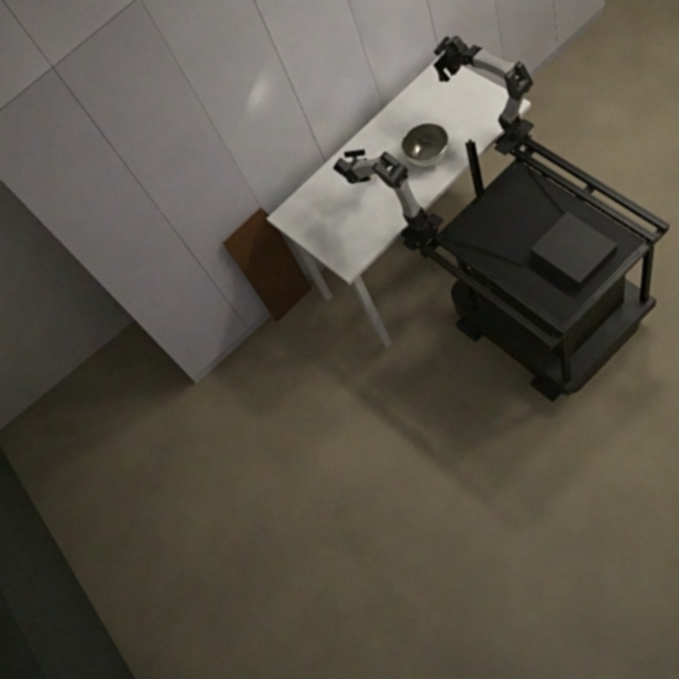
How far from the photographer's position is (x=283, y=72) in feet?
12.334

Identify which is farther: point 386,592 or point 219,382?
point 219,382

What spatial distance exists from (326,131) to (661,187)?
5.758 ft

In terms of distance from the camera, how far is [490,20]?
4.462 meters

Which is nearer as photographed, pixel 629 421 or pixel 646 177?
pixel 629 421

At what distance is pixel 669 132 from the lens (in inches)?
182.38

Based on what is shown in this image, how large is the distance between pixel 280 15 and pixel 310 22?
17.4 cm

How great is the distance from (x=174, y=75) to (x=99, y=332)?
1930mm

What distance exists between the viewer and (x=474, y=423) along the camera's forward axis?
4.160 m

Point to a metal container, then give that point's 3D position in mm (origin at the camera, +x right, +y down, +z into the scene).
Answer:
(420, 148), at (375, -887, 4061)

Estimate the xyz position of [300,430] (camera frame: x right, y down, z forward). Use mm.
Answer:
(-197, 454, 4395)

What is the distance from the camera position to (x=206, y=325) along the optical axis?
4.427m

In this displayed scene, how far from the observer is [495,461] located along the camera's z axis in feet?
13.275

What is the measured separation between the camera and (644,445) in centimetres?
389.5

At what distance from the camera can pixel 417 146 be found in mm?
4060

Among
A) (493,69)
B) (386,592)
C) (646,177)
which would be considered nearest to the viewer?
(493,69)

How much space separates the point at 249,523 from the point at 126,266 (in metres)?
1.366

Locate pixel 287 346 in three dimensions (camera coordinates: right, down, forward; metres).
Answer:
(-0.274, 0.035, 4.650)
